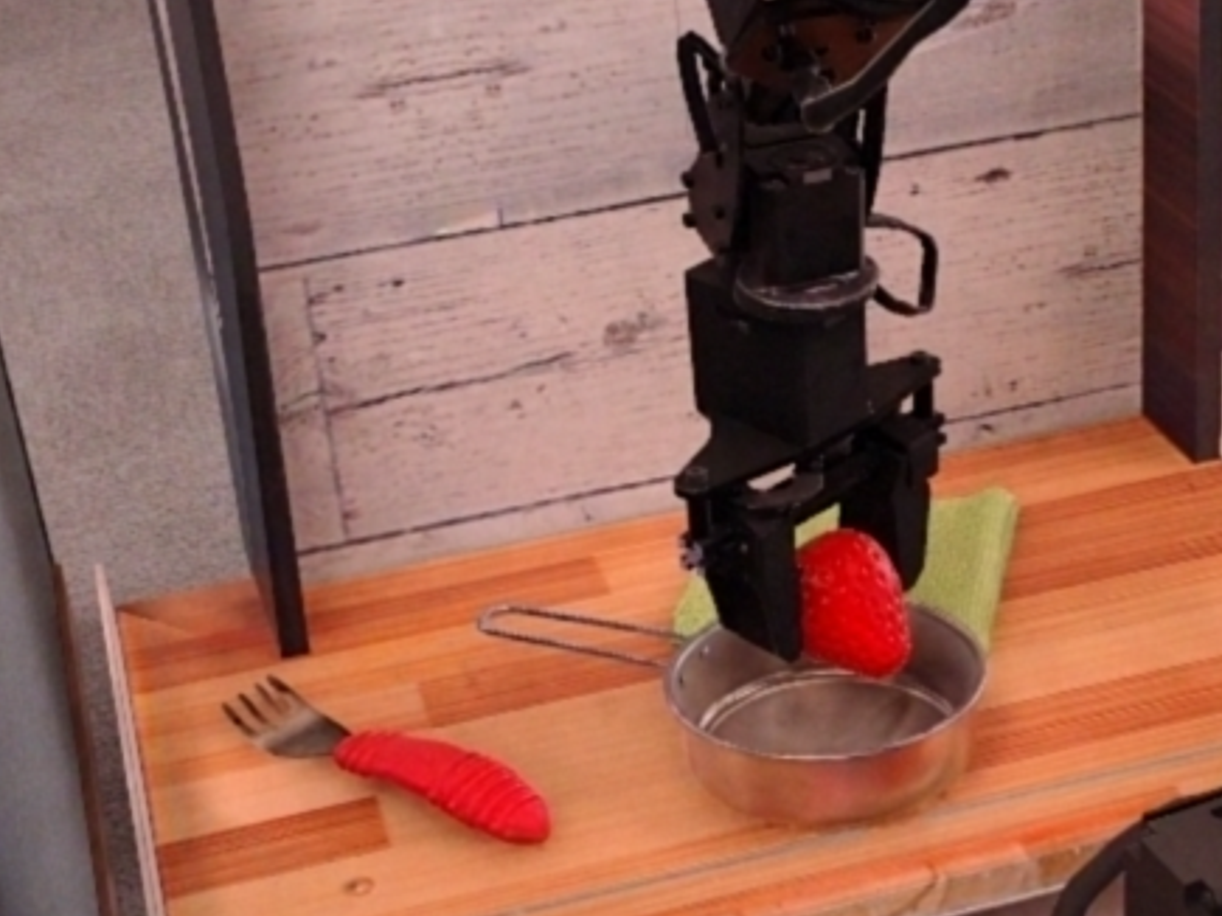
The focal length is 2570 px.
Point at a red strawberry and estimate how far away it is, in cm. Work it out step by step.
Location: (852, 585)
Opposite edges: (848, 528), (857, 674)
Size in the image = √((857 − 848)² + (674 − 528)²) = 146 px
Physical size ≈ 4.3 cm
Distance from the camera = focal length × physical size ÷ size in the image = 2570 × 4.3 ÷ 146 = 75.7 cm
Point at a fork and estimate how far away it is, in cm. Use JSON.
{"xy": [448, 768], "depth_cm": 76.1}
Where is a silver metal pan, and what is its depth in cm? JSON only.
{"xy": [737, 715], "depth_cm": 80.4}
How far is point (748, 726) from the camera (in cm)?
79.8
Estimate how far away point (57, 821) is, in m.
1.373
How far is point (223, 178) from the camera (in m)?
0.770
